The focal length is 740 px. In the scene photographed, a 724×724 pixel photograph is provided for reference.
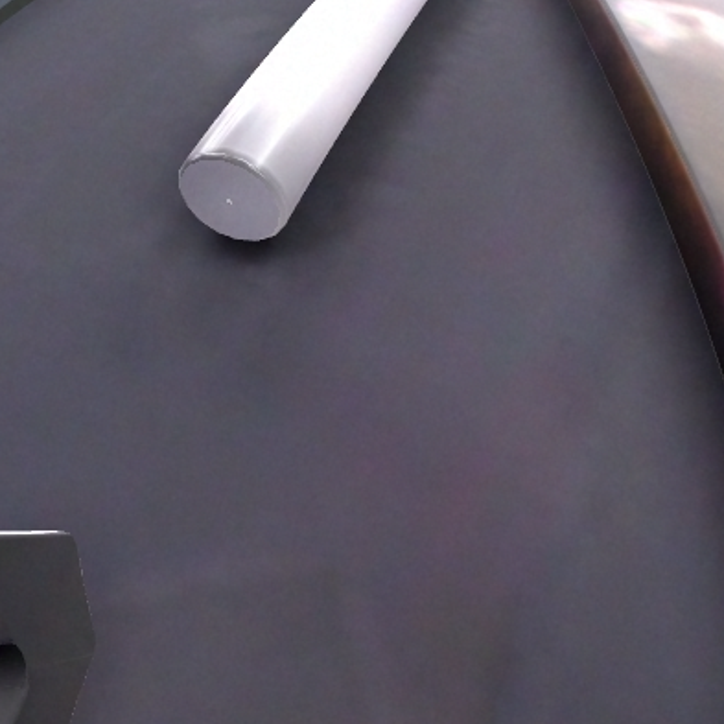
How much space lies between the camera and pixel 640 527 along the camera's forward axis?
0.111 metres

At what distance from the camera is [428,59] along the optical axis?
178mm

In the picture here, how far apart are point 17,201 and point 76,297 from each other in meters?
0.035

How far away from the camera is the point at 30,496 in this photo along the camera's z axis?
11.3 centimetres

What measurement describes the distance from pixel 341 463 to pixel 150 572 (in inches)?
1.37

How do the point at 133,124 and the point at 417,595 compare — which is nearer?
the point at 417,595

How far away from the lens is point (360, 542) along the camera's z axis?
10.9 centimetres

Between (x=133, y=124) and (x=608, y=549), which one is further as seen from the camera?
(x=133, y=124)

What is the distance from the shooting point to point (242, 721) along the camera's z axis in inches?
3.71

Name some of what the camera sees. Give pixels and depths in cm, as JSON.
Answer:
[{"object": "long white rod", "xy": [303, 85], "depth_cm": 13.5}]

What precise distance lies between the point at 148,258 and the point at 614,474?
3.76 inches

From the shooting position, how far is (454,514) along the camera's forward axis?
0.112m

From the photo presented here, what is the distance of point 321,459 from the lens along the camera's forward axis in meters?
0.117

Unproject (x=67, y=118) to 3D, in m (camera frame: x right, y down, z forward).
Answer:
(-0.072, -0.060, 0.165)

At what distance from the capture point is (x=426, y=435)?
0.120 metres

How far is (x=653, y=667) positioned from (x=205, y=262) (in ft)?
0.351

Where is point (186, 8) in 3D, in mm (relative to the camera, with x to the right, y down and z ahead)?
(-52, -102, 193)
